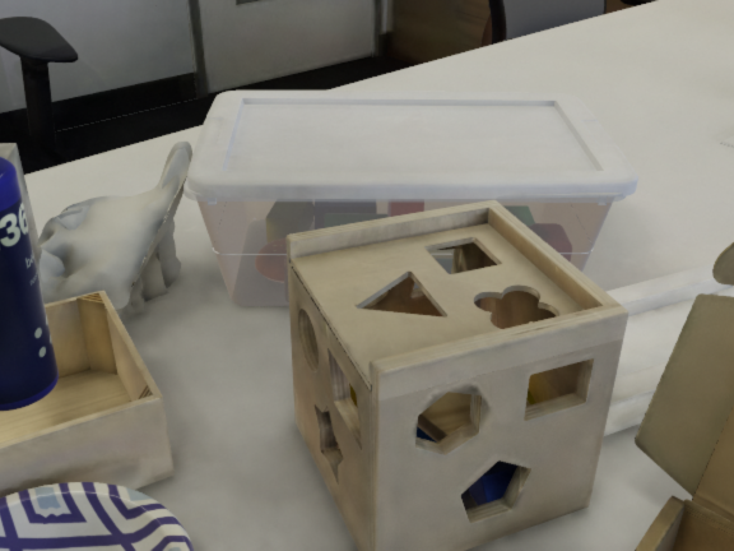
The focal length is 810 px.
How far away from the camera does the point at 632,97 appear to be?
112.4cm

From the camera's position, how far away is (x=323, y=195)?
58.6 cm

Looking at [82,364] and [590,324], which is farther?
[82,364]

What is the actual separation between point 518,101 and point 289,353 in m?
0.322

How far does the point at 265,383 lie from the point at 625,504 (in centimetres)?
25.5

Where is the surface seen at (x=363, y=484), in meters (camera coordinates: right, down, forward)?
(-0.002, 0.107, 0.420)

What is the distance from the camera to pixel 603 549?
0.457 meters

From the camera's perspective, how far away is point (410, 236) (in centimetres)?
49.8

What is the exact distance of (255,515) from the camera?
47.9cm

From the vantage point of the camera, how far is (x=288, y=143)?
661 mm

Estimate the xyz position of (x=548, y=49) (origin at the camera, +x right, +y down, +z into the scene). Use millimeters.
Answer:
(298, -371, 1324)

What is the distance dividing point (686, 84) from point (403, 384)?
978 mm

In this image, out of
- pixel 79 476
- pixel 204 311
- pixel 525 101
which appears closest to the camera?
pixel 79 476

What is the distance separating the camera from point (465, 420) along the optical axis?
0.447 metres

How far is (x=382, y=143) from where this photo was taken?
664 millimetres

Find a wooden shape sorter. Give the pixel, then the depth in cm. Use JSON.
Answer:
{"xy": [516, 316], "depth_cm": 50.4}

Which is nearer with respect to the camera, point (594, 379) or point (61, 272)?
point (594, 379)

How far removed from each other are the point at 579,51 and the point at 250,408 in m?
0.979
